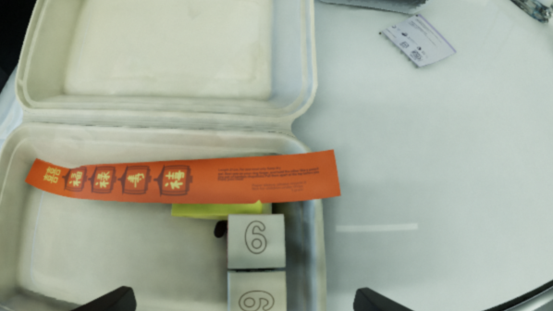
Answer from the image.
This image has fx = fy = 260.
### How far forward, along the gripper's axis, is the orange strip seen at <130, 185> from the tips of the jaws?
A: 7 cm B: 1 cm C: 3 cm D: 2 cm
A

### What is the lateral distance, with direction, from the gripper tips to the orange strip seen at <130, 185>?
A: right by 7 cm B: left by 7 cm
B

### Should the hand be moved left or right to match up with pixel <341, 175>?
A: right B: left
A

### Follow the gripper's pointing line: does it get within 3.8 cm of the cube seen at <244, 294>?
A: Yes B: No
A

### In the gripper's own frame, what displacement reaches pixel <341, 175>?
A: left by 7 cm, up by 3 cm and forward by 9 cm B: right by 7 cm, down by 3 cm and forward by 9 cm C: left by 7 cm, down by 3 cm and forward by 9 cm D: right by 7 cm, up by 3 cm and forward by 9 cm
D

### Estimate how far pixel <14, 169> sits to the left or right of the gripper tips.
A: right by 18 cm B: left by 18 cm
B

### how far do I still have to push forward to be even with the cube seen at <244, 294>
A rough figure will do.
3 cm

